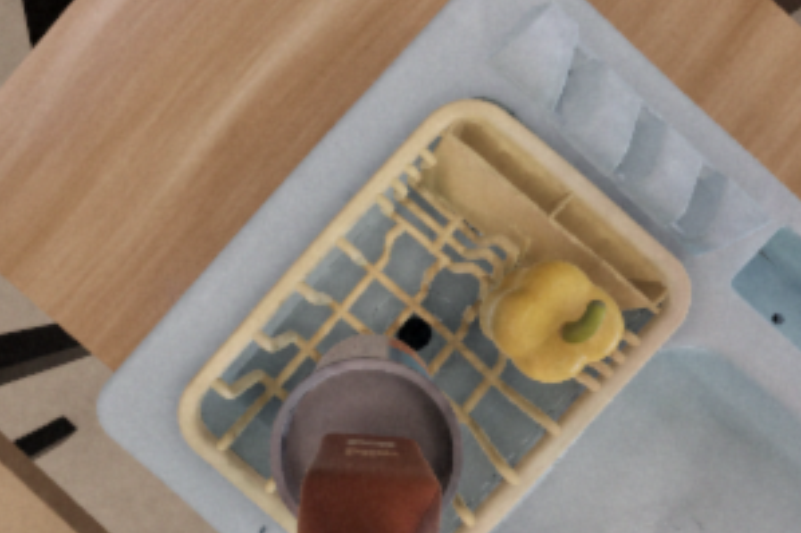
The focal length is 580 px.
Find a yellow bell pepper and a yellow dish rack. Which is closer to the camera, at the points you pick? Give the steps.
Yellow bell pepper: pixel (531, 328), depth ~ 21.5 cm
Yellow dish rack: pixel (507, 167), depth ~ 25.3 cm
Depths: 21.5 < 25.3
Closer: yellow bell pepper
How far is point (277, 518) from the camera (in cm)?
23.1
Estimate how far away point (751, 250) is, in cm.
23.6
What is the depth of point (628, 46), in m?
0.234
